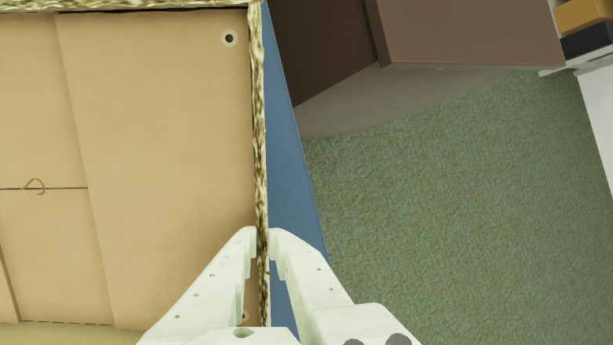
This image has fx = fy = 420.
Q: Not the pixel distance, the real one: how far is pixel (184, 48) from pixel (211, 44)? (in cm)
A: Roughly 1.1 centimetres in a straight line.
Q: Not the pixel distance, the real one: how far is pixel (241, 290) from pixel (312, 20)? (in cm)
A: Roughly 69.9 centimetres in a straight line.
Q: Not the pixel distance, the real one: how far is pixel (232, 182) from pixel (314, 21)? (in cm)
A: Roughly 63.4 centimetres in a straight line.
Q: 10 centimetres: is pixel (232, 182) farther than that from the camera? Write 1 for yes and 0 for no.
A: 1
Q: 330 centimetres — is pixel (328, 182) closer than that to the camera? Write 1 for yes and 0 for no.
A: 1
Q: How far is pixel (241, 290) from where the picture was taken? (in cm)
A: Estimated at 12.9 centimetres.
